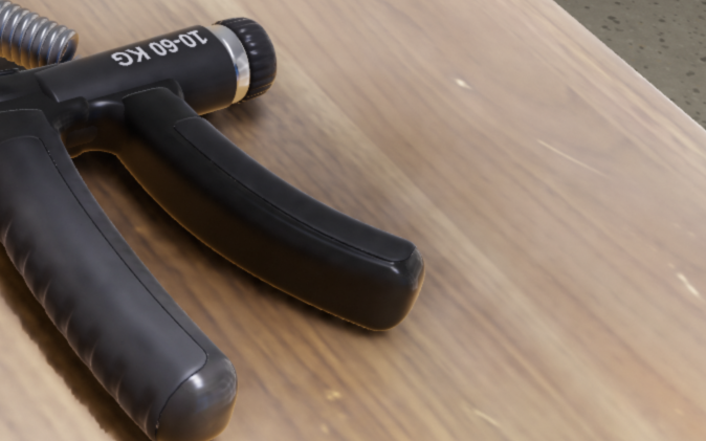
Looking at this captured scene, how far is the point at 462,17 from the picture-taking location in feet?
1.583

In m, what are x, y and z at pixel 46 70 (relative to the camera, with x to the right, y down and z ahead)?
(-0.075, -0.037, 0.378)

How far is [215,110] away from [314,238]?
0.067m

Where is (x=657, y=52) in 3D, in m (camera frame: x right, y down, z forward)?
(0.432, -0.238, 2.182)

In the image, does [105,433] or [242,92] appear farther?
[242,92]

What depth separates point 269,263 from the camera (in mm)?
362

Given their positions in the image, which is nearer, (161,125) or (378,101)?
(161,125)

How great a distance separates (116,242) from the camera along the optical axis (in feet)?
1.114

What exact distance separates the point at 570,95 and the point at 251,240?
14.3 cm

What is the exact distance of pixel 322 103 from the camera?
1.415 feet

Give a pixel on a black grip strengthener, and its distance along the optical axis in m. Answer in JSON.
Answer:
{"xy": [57, 260], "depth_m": 0.334}

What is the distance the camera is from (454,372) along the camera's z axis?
0.366m

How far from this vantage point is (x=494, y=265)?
0.398 metres

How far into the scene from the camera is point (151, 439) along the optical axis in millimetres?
322

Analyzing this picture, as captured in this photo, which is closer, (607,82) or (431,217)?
(431,217)

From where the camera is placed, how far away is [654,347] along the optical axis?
0.390 metres

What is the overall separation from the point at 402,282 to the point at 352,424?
0.113ft

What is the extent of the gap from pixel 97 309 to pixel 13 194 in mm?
39
